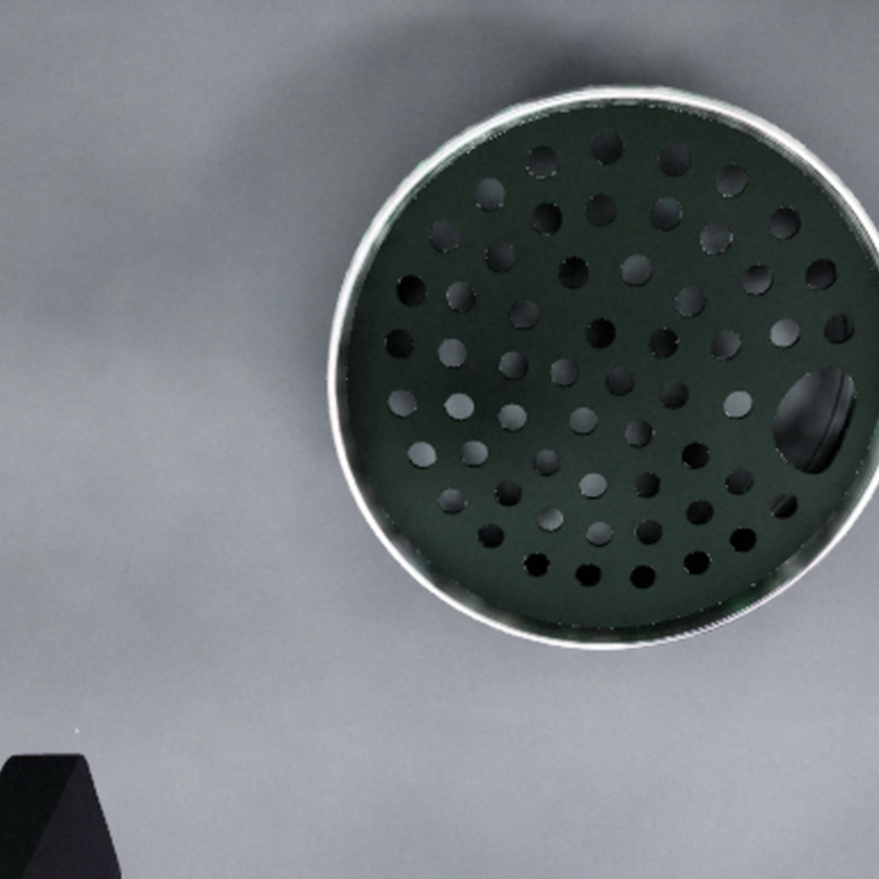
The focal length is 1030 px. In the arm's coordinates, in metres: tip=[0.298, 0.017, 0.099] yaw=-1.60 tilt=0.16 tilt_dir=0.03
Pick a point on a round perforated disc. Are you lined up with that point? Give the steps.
Round perforated disc: at (694, 369)
Where the gripper would land: (533, 524)
Offset right in the image: about 0.025 m
Offset up in the image: about 0.027 m
Image right, in the arm's axes = (cos(yaw), sin(yaw)) = (cos(-1.60), sin(-1.60)) = (-0.029, -1.000)
Image up, in the arm's axes = (-sin(yaw), cos(yaw)) = (1.000, -0.029)
Move = offset right * image right + offset up * image up = 0.025 * (-0.029, -1.000) + 0.027 * (1.000, -0.029) = (0.026, -0.026) m
Target = tip + move = (0.298, 0.017) + (0.026, -0.026) = (0.324, -0.009) m
Distance to move = sqrt(0.026^2 + (-0.026)^2) = 0.037 m
Lined up (within 0.02 m)? 0.037 >= 0.02, so no
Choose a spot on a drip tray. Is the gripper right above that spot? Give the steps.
Drip tray: at (877, 456)
Where the gripper would land: (533, 524)
Offset right in the image: about 0.054 m
Offset up in the image: about 0.014 m
Image right, in the arm's axes = (cos(yaw), sin(yaw)) = (cos(-1.60), sin(-1.60)) = (-0.029, -1.000)
Image up, in the arm's axes = (-sin(yaw), cos(yaw)) = (1.000, -0.029)
Move = offset right * image right + offset up * image up = 0.054 * (-0.029, -1.000) + 0.014 * (1.000, -0.029) = (0.012, -0.054) m
Target = tip + move = (0.298, 0.017) + (0.012, -0.054) = (0.310, -0.037) m
Distance to move = sqrt(0.012^2 + (-0.054)^2) = 0.055 m
Lined up (within 0.02 m)? 0.055 >= 0.02, so no
